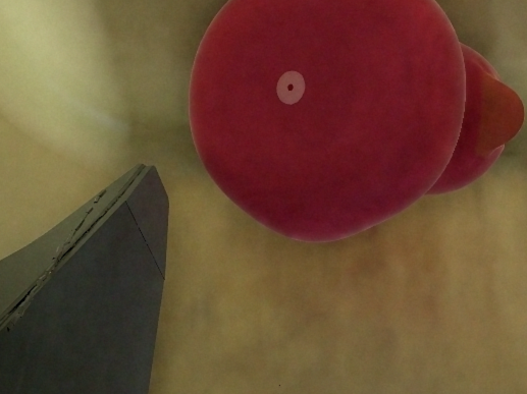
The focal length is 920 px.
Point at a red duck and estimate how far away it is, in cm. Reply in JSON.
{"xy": [353, 47], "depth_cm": 13.1}
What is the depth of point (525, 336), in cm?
15.9
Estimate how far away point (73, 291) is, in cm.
10.8
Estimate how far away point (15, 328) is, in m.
0.091
